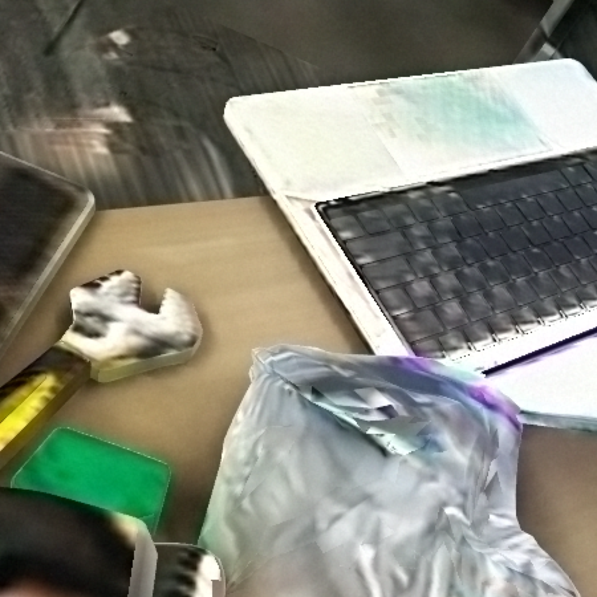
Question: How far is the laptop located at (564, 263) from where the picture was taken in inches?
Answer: 20.7 inches

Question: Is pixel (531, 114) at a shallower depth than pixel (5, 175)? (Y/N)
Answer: N

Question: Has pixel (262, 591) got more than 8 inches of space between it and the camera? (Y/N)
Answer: Y

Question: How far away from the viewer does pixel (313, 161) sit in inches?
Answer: 20.7 inches

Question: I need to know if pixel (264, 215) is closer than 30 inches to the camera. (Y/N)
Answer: Y

